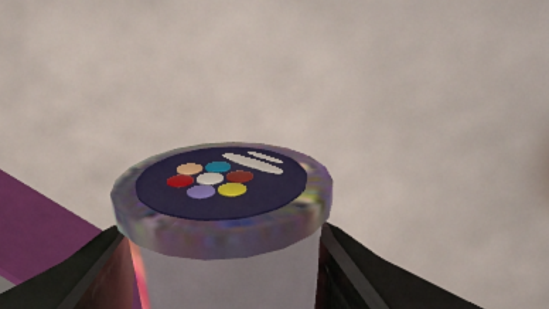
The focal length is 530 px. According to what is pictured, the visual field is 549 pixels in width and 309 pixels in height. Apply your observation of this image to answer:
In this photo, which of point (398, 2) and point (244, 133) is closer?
point (398, 2)

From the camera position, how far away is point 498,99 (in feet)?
0.562

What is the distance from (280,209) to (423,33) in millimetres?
92

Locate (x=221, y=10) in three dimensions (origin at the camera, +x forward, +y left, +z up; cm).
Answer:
(17.4, 1.8, 4.7)

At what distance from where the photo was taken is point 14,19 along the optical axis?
0.609 ft

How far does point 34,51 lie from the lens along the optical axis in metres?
0.189

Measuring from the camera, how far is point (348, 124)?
180 mm

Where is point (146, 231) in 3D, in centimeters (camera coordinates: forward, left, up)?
(9.6, 2.4, -1.4)

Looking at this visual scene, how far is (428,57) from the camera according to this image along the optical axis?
17.0 cm

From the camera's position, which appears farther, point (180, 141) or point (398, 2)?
point (180, 141)

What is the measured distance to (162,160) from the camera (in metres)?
0.123

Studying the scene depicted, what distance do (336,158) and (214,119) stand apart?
45 mm

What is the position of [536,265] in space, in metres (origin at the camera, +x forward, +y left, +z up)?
(0.187, -0.088, -0.038)

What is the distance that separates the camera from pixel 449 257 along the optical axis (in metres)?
0.191

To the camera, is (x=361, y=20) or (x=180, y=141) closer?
(x=361, y=20)

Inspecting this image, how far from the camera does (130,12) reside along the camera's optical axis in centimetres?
17.9

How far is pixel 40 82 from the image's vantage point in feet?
0.631

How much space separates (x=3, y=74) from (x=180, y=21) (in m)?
0.075

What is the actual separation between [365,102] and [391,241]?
5.1 cm

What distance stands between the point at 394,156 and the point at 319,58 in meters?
0.041

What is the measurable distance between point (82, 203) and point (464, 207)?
0.143m
